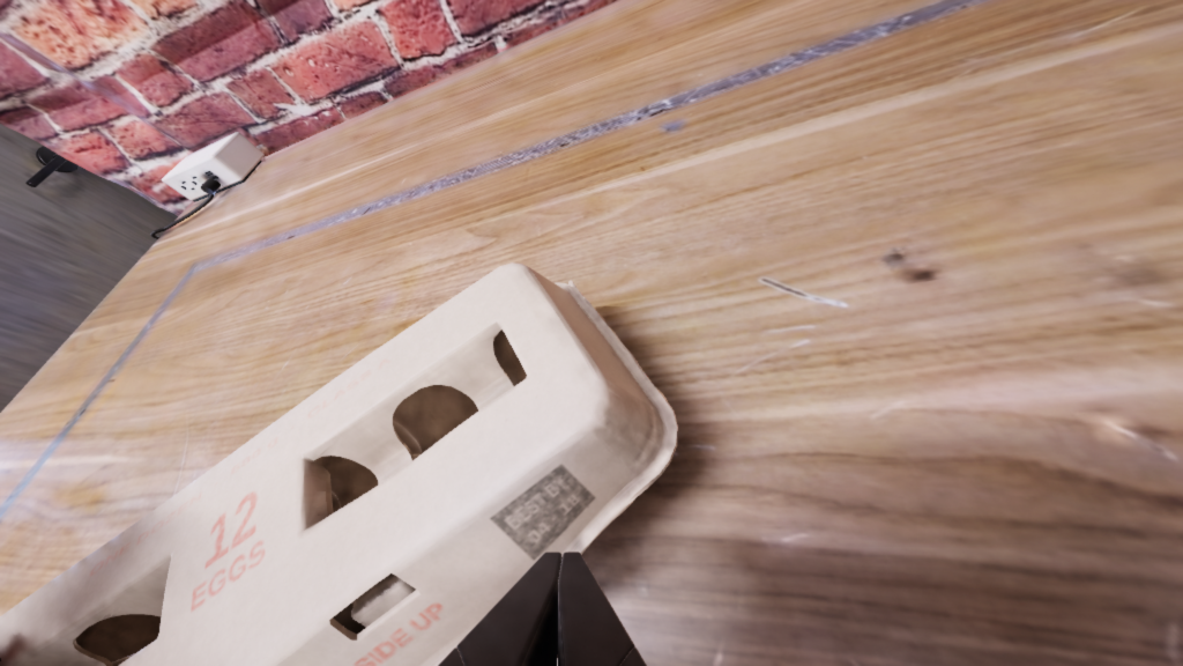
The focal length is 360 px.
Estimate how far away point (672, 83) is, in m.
0.304
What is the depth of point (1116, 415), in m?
0.116
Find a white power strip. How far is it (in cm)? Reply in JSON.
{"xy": [232, 167], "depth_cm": 58.1}
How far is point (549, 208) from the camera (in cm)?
27.5
